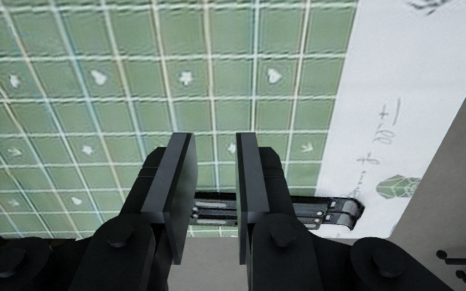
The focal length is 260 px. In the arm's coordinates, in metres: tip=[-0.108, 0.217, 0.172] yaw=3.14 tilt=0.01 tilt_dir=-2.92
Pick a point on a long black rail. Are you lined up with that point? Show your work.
Long black rail: at (312, 216)
Going straight down, the gripper lands at: (225, 32)
Gap right in the picture ~ 0.131 m
Gap up in the picture ~ -0.268 m
Picture right, in the arm's axes = (cos(yaw), sin(yaw)) = (cos(3.14), sin(3.14)) = (-1.000, 0.002)
Picture up, in the arm's axes = (-sin(yaw), cos(yaw)) = (-0.002, -1.000)
Move = gap right * picture right + gap up * picture up = 0.131 * (-1.000, 0.002) + (-0.268) * (-0.002, -1.000) = (-0.130, 0.268) m
Goal = tip + move = (-0.108, 0.217) + (-0.130, 0.268) = (-0.238, 0.485) m
Distance to move = sqrt((-0.130)**2 + 0.268**2) = 0.298 m
Lined up (within 0.02 m)? 0.298 >= 0.02, so no
